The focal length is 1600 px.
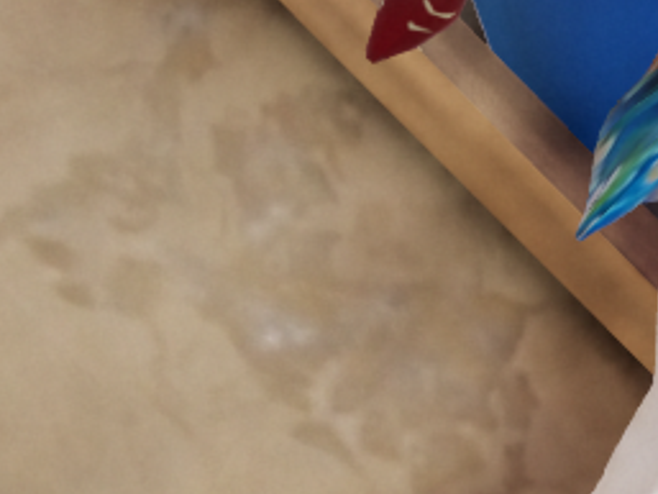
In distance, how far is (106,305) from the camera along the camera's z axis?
448mm

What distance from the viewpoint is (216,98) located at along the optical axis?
0.493 m

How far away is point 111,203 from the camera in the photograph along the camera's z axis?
1.514 ft

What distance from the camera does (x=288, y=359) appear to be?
0.469m

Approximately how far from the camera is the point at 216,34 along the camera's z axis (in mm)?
502

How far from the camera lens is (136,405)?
17.33 inches

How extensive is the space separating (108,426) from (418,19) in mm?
184

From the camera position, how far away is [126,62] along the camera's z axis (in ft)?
1.584

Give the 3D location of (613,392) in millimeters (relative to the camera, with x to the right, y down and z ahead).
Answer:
(93, 48, 522)

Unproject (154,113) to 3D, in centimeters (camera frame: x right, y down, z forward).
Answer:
(-5.2, -4.0, 48.0)

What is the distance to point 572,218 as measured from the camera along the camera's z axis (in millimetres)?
497

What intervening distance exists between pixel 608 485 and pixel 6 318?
180mm

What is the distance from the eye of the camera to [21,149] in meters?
0.455

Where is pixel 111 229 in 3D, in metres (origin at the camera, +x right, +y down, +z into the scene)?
(-0.062, -0.005, 0.458)
